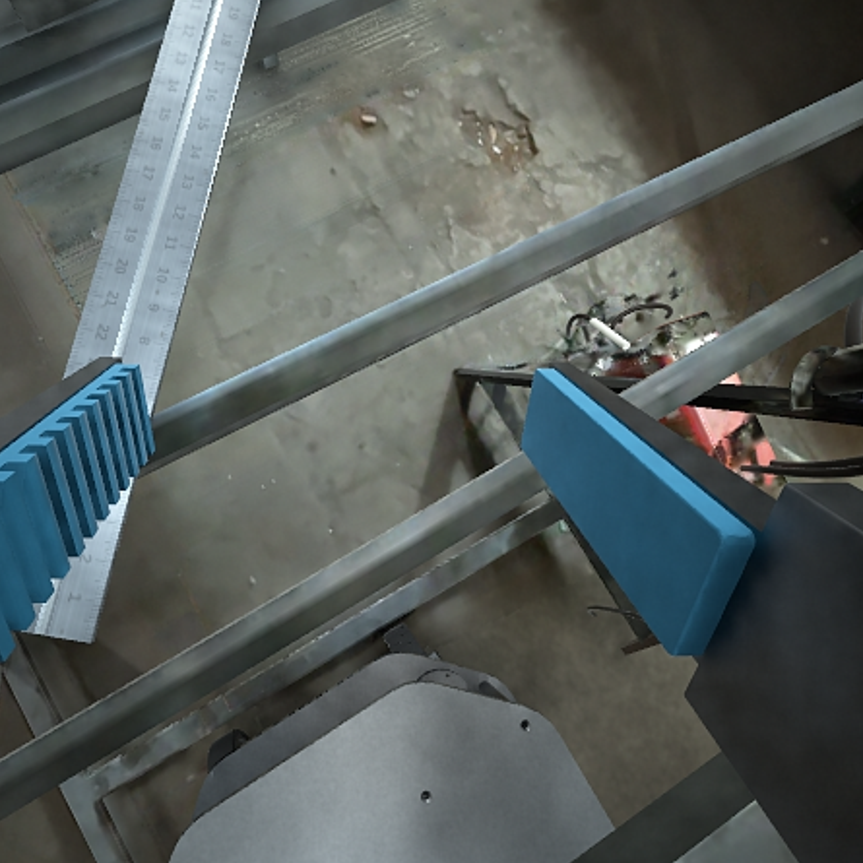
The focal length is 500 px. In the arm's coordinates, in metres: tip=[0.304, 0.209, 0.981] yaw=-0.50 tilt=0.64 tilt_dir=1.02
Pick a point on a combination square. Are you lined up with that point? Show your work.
Combination square: at (196, 99)
Going straight down, the gripper lands at: (318, 519)
Gap right in the picture ≈ -0.041 m
Gap up in the picture ≈ 0.107 m
Picture right, in the arm's axes = (cos(yaw), sin(yaw)) = (cos(-0.50), sin(-0.50)) = (0.878, -0.479)
Picture up, in the arm's axes = (-sin(yaw), cos(yaw)) = (0.479, 0.878)
Move = gap right × picture right + gap up × picture up = -0.041 × (0.878, -0.479) + 0.107 × (0.479, 0.878) = (0.015, 0.114) m
New position = tip + move = (0.304, 0.209) + (0.015, 0.114) = (0.319, 0.323) m
Distance to move = √(0.015² + 0.114²) = 0.115 m
Lined up (within 0.02 m)? 0.115 ≥ 0.02, so no
